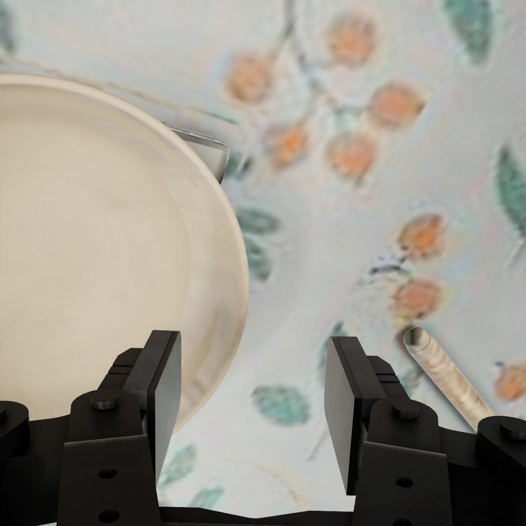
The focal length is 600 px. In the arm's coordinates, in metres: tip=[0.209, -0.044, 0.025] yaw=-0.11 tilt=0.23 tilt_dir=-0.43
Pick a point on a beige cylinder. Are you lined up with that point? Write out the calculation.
Beige cylinder: at (469, 404)
Spot straight below the gripper: (225, 311)
Offset right in the picture ≈ 0.127 m
Offset up in the picture ≈ -0.075 m
Picture right, in the arm's axes = (cos(yaw), sin(yaw)) = (cos(-0.11), sin(-0.11)) = (0.994, -0.110)
Picture up, in the arm's axes = (-sin(yaw), cos(yaw)) = (0.110, 0.994)
Move = offset right * picture right + offset up * picture up = 0.127 * (0.994, -0.110) + (-0.075) * (0.110, 0.994) = (0.118, -0.089) m
New position = tip + move = (0.209, -0.044) + (0.118, -0.089) = (0.327, -0.133) m
Distance to move = sqrt(0.118^2 + (-0.089)^2) = 0.148 m
Lined up (within 0.02 m)? 0.148 >= 0.02, so no
